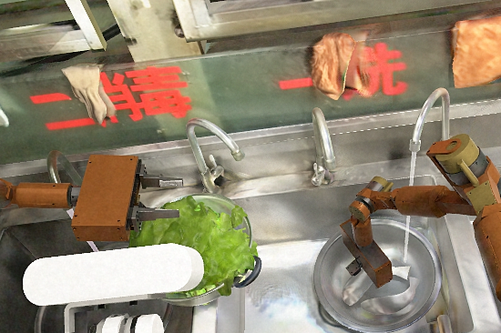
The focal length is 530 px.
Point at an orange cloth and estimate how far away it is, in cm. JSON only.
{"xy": [496, 36], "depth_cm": 107.8}
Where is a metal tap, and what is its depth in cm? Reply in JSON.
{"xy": [54, 170], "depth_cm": 109.0}
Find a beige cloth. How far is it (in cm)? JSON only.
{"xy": [87, 83], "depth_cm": 115.5}
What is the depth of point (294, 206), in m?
1.351
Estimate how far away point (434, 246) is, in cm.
137.0
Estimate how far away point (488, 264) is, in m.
0.652
